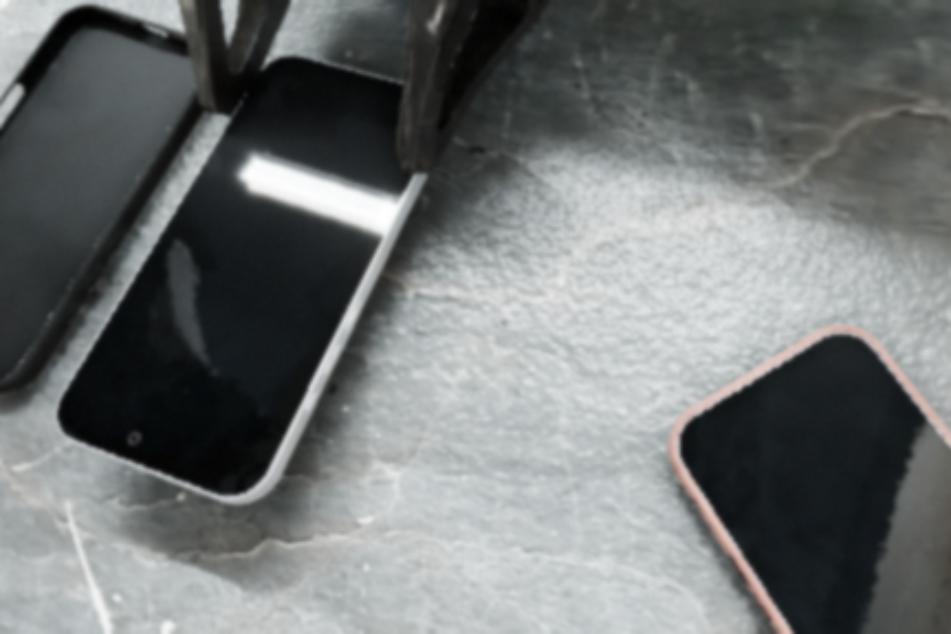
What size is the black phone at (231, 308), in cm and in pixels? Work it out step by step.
Physical span ≈ 14.6 cm
Edge pixels: (151, 474), (349, 68)
Apparent span = √((349 - 151)² + (474 - 68)²) = 452 px
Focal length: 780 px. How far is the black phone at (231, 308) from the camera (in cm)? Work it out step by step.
Depth = focal length × physical span / apparent span = 780 × 14.6 / 452 = 25.2 cm
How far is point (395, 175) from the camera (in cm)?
25.2
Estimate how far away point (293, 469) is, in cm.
25.5
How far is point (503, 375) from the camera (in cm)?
25.8
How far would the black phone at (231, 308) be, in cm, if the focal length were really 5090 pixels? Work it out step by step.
Depth = focal length × physical span / apparent span = 5090 × 14.6 / 452 = 164.4 cm
